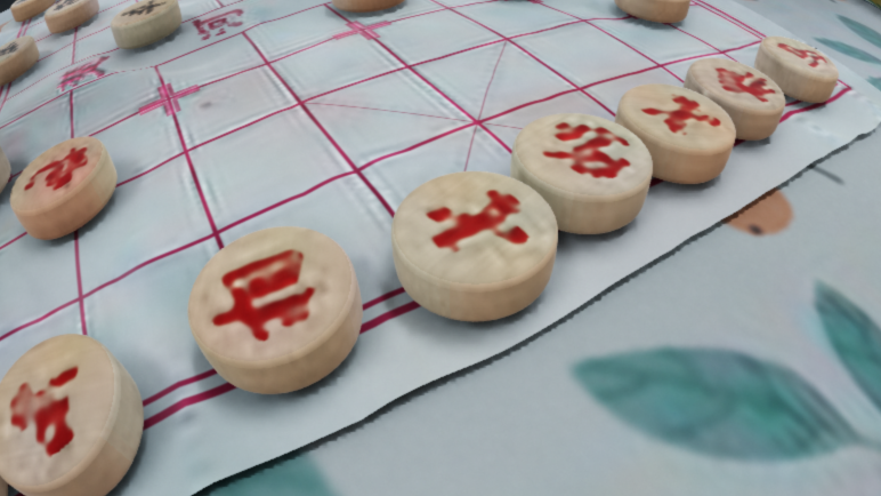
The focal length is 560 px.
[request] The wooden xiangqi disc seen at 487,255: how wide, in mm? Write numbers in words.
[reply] twenty-three millimetres
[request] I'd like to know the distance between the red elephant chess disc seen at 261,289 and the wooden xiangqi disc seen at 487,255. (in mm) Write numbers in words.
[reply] thirty-one millimetres
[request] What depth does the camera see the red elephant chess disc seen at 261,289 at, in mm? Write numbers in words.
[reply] seventy-one millimetres
